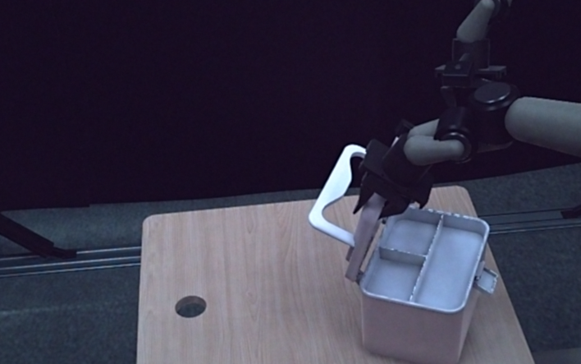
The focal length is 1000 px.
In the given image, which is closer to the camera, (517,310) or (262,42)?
(517,310)

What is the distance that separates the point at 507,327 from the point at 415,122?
128.9cm

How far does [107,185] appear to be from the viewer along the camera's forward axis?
9.377ft

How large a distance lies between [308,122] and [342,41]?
25.7cm

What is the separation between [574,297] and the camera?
98.16 inches

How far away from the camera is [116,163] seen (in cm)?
282.3

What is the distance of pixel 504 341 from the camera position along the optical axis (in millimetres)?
1542

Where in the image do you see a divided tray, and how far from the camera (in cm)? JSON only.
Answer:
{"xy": [451, 245], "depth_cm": 157.1}

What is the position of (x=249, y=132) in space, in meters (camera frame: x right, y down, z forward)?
(-0.113, -0.137, 2.798)

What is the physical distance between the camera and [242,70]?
2.695 m

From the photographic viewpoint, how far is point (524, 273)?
257.3cm

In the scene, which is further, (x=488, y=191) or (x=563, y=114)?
(x=488, y=191)

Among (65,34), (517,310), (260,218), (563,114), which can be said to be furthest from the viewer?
(65,34)

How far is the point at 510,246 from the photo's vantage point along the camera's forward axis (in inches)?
104.57

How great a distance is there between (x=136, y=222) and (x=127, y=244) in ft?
0.394

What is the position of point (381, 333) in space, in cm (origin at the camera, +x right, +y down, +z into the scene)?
(13.5, 22.5, 149.7)

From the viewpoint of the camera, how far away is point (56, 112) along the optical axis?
2.735 meters

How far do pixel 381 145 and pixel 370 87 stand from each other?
1.407 m
